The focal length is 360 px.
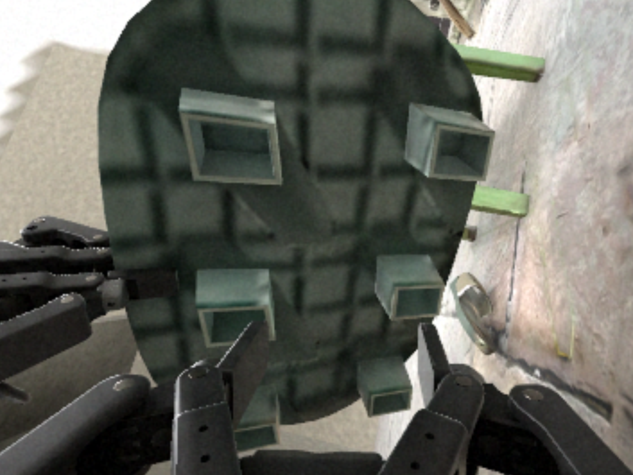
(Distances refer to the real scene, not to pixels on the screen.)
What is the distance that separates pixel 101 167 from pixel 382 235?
0.183 meters

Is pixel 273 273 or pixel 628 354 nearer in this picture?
pixel 273 273

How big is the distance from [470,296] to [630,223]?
48.3 centimetres

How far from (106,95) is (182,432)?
171 millimetres

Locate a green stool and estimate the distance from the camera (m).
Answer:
(513, 61), 0.629 m

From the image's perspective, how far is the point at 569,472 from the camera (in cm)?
7.7

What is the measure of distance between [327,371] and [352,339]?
0.044 metres

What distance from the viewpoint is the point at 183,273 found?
26.4 cm

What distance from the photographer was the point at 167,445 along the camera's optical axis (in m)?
0.116

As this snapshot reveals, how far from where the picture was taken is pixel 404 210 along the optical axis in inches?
10.49

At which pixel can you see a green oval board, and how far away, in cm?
(264,115), 18.5 cm

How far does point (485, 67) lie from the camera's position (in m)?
0.644

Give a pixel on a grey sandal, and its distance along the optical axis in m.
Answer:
(467, 298), 0.754 m

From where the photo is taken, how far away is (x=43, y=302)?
24.0cm

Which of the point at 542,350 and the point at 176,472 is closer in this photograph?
the point at 176,472

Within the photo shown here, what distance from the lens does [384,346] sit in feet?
1.170

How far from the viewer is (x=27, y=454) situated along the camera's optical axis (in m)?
0.093

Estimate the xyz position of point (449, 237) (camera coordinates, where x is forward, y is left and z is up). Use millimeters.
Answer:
(291, -112, 1)

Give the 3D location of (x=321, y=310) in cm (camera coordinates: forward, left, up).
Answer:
(31.1, -0.7, -5.9)

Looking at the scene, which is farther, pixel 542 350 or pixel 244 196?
pixel 542 350
